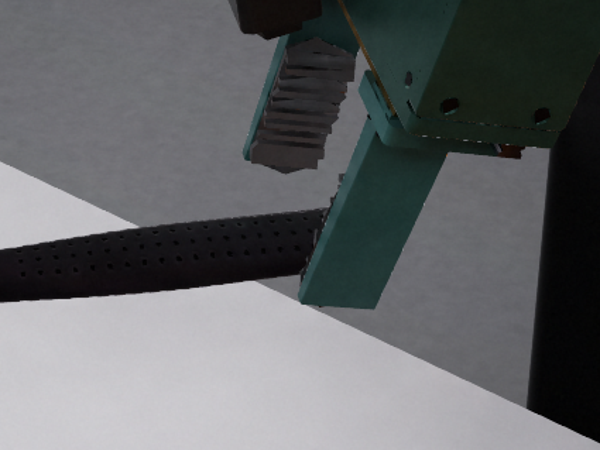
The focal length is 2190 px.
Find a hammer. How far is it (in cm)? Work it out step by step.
Pixel: (290, 237)
Edges: (101, 232), (108, 295)
Span in pixels = √((108 − 101)² + (295 − 232)²) = 63 px
Physical span ≈ 2.1 cm
Distance from the camera = focal length × physical span / span in pixels = 2190 × 2.1 / 63 = 73.0 cm
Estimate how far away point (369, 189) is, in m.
0.62
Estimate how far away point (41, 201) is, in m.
1.06
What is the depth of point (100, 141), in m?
2.50
